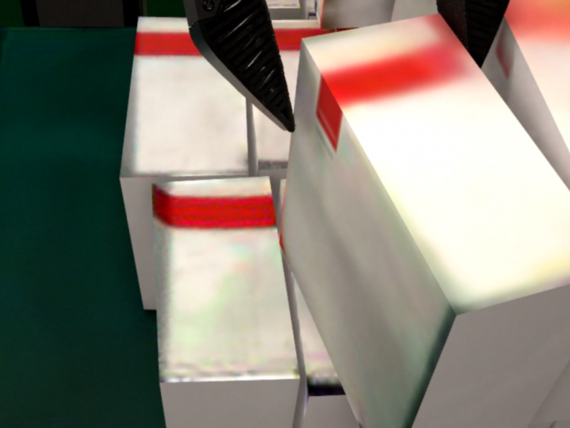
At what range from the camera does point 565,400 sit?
0.385m

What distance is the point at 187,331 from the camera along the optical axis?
1.356 feet

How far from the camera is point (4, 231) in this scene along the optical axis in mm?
607

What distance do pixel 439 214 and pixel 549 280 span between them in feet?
0.133

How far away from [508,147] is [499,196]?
0.080 ft

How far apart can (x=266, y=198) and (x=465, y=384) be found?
0.182m

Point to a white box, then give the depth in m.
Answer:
(424, 267), 0.286 m

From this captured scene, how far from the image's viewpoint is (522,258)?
287 mm

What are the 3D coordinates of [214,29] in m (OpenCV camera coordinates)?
(-0.026, -0.068, 0.325)

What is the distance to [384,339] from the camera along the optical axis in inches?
13.22

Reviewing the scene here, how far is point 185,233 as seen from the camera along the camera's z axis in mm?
450

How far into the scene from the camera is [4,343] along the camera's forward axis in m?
0.551

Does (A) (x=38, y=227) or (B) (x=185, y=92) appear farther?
(A) (x=38, y=227)

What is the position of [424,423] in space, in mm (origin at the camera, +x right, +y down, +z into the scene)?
(51, 78, 331)

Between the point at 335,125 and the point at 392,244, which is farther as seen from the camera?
the point at 335,125

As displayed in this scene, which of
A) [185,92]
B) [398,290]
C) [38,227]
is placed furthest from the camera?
[38,227]

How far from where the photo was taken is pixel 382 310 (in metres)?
0.331

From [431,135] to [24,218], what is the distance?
37.8 cm
